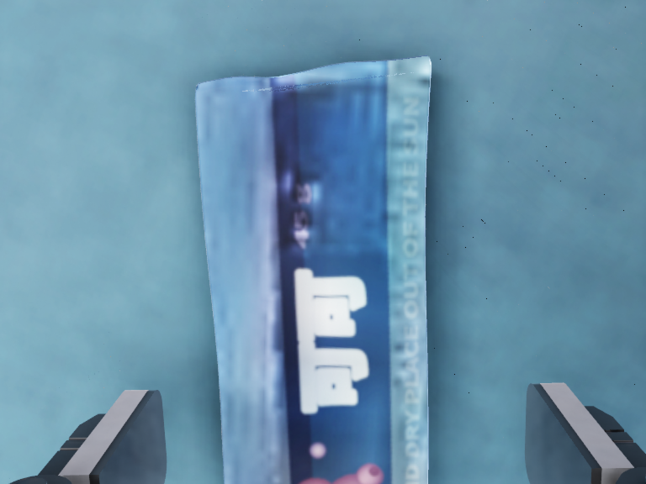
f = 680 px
### Which lies at the greater depth: the point at (436, 337) or the point at (391, 303)? Answer in a sentence.
For the point at (436, 337) versus the point at (391, 303), the deeper object is the point at (436, 337).

### So how far away from us is the point at (450, 286) in this picture in inches? Answer in a sentence.
Along the camera's viewing axis, the point at (450, 286) is 7.0 inches out.

### camera to the point at (451, 32) distance pls
Use inches. Answer in a sentence.
The point at (451, 32) sits 6.6 inches from the camera.

